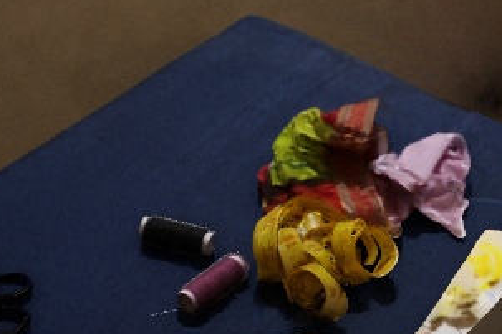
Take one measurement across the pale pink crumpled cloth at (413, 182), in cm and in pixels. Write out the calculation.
Real size ≈ 7.5 cm
Edges: (374, 181), (465, 185)
Apparent size = sqrt((465 - 374)^2 + (185 - 181)^2) = 91 px
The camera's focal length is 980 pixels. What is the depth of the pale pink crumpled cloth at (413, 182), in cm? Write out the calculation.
Depth = focal length * real size / apparent size = 980 * 7.5 / 91 = 80.8 cm
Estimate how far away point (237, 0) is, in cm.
120.5
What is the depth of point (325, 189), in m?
0.772
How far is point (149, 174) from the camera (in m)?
0.799
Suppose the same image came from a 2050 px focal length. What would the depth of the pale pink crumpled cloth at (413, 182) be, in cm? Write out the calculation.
Depth = focal length * real size / apparent size = 2050 * 7.5 / 91 = 169.0 cm
